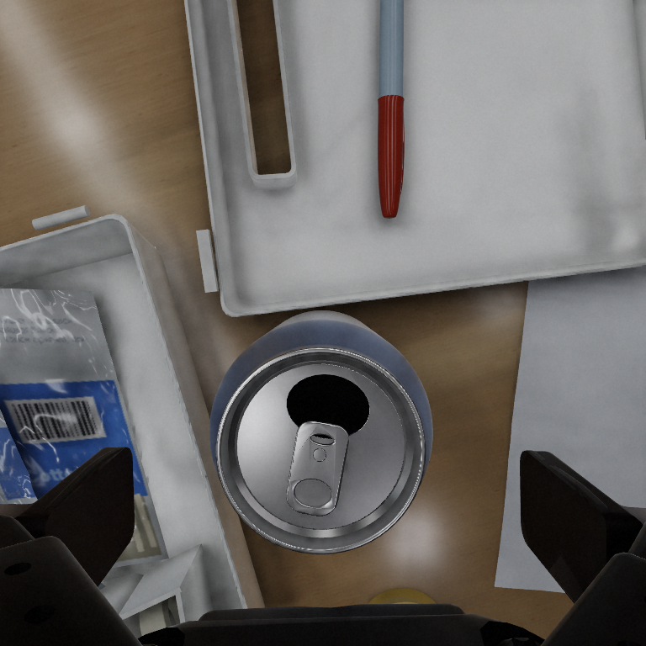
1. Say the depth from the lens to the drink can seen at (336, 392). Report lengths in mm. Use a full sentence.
The drink can seen at (336, 392) lies at roughly 135 mm from the camera.
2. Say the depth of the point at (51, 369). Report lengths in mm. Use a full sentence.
The point at (51, 369) lies at roughly 232 mm from the camera.
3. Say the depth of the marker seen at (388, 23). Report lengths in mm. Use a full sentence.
The marker seen at (388, 23) lies at roughly 228 mm from the camera.
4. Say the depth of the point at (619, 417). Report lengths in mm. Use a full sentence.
The point at (619, 417) lies at roughly 252 mm from the camera.
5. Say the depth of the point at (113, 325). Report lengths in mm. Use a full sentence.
The point at (113, 325) lies at roughly 249 mm from the camera.
